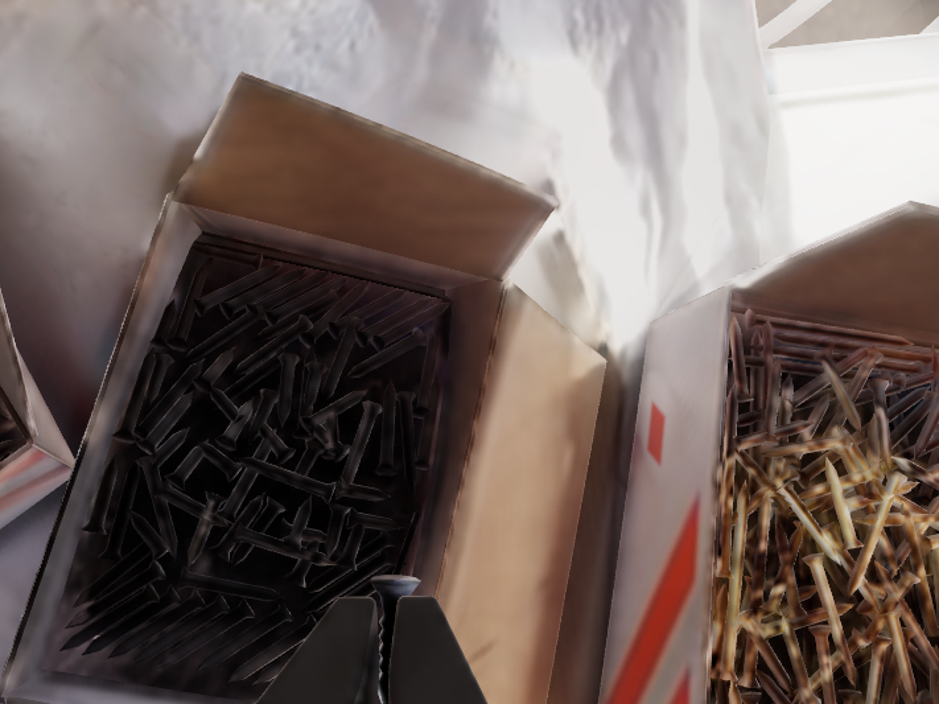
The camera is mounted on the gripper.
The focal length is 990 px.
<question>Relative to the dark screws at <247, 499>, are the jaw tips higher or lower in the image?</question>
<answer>The jaw tips are lower in the image.</answer>
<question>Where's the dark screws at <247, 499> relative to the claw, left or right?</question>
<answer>Left, I think.</answer>
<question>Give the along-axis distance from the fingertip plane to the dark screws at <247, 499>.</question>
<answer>107 millimetres forward.</answer>
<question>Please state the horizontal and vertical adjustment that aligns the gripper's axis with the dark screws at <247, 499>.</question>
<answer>Move the gripper 42 millimetres left and 61 millimetres down.</answer>
